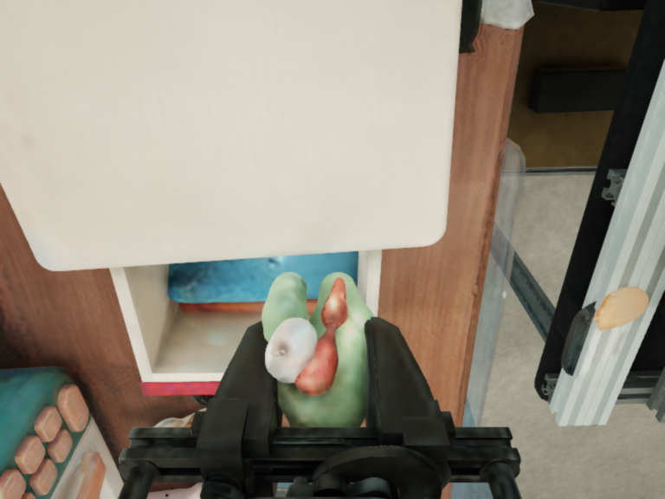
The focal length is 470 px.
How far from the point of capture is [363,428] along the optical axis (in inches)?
4.85

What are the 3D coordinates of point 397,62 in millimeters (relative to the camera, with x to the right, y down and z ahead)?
(19, -55, 137)

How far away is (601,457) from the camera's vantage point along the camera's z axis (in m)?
1.48

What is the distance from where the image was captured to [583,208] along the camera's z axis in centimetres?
102.0

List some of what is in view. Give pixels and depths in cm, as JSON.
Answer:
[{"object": "black rectangular block", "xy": [564, 87], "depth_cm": 68.9}, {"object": "green plush toy", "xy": [326, 345], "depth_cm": 13.4}]

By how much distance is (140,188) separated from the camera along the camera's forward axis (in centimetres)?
15.5

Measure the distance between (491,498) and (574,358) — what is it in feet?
0.76

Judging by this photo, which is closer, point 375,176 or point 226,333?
point 375,176

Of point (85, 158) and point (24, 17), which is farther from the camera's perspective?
point (85, 158)

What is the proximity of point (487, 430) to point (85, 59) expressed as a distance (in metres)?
0.15

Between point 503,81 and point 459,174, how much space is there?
5.3 cm

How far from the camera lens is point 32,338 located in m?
0.32

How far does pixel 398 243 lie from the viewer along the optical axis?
168 millimetres

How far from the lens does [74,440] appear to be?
1.055 feet

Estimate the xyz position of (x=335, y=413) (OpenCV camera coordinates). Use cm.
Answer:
(0.1, 4.6, 13.2)

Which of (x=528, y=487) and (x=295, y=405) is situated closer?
(x=295, y=405)

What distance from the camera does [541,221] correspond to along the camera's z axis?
1034 millimetres

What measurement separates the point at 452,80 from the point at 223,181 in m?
0.08
